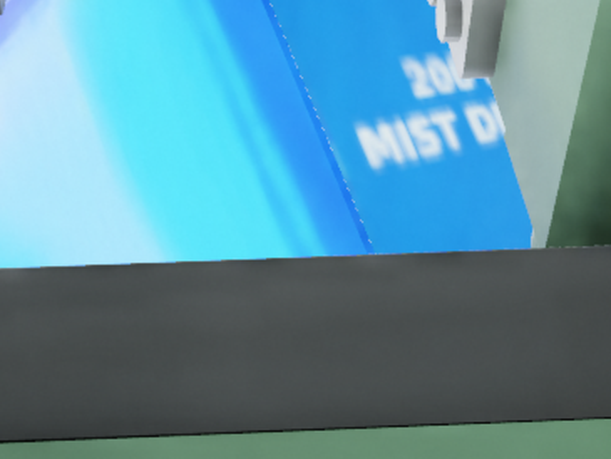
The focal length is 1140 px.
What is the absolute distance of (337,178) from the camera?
112 mm

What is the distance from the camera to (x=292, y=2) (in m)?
0.117

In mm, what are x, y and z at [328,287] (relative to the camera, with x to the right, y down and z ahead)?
(1, 1, 27)

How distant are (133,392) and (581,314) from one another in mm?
11

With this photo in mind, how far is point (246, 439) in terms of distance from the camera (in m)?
0.024

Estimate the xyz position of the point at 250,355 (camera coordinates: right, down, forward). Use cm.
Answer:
(-0.1, 0.3, 2.6)

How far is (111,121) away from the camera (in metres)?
0.134

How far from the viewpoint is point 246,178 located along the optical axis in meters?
0.121

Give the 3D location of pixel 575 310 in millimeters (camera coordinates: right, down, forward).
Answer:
(6, 2, 27)

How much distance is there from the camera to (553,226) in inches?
2.33

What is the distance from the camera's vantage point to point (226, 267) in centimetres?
2.8

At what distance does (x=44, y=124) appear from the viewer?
0.144m

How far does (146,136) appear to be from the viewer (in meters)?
0.131
